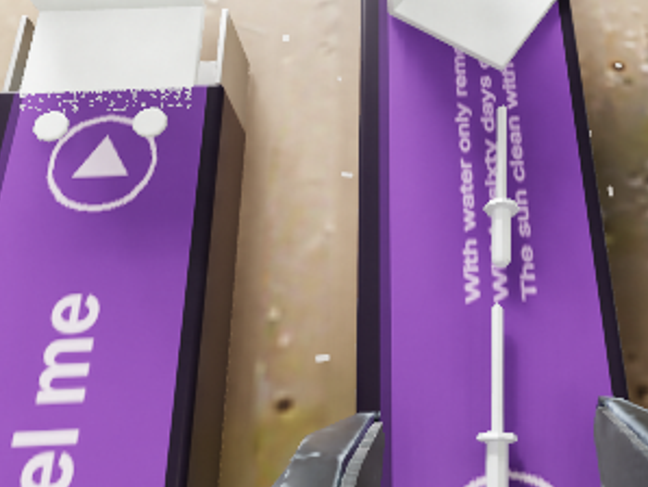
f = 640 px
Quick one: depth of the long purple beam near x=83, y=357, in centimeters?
14.0cm.
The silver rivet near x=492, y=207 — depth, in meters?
0.135m.
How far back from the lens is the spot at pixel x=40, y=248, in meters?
0.153m.
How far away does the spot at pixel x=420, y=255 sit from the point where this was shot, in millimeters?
138mm.
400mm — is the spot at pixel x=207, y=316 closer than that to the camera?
Yes.
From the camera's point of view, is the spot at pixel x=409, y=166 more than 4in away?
Yes.
